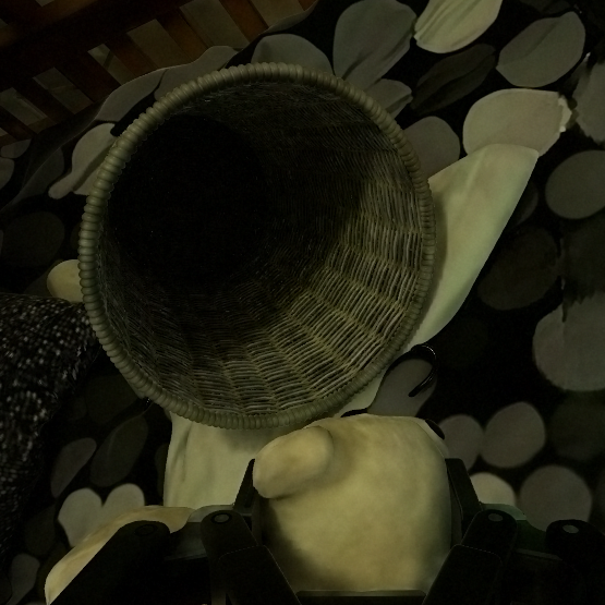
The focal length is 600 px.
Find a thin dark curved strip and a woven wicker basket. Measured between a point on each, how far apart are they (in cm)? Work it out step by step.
Thin dark curved strip: at (436, 358), depth ≈ 53.1 cm
Woven wicker basket: at (190, 216), depth ≈ 67.6 cm
Difference across the image ≈ 29.8 cm
Depth difference = 67.6 - 53.1 = 14.5 cm
Distance = √(difference across the image² + depth difference²) = √(29.8² + 14.5²) = 33.1 cm
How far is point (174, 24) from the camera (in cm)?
87.0
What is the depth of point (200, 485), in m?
0.554
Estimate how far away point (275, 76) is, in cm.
39.9
